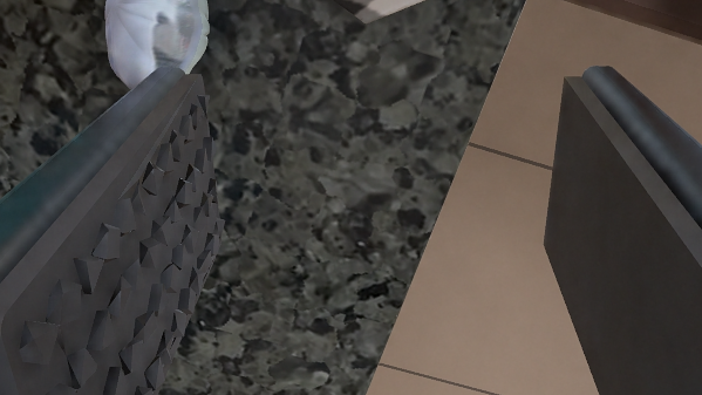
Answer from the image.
[request] Checking: how far is the white fabric puff at 147,32 from my camera right now (centimetres)? Round it. Digits only.
[reply] 16
[request] How far does the spot at 155,332 lie from the point of view of this shot (centimetres)? Round it. Digits only.
[reply] 7
[request] Find the distance between the spot at 591,108 and the camera. In centimetres, please. Round it. Digits only.
[reply] 7
[request] Given the spot at 600,72 and the spot at 433,254, return the one farther from the camera.
[reply] spot at 433,254
